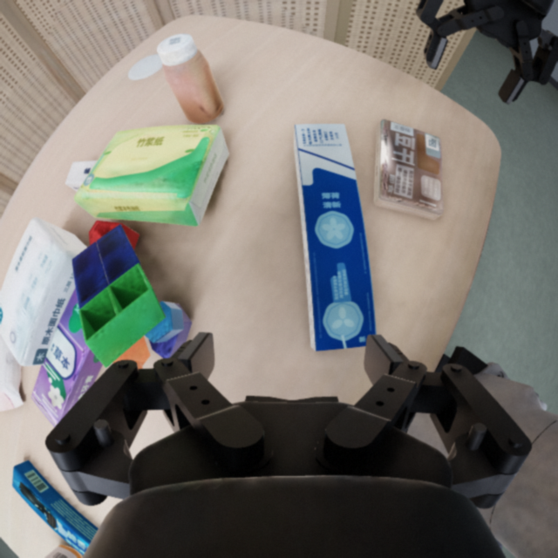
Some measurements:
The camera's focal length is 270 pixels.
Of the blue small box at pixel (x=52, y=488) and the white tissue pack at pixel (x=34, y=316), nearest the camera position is the white tissue pack.
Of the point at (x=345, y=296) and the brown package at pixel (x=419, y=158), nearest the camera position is the point at (x=345, y=296).
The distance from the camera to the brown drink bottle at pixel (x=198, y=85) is 24 cm.
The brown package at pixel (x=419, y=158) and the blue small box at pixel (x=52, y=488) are 70 cm apart.
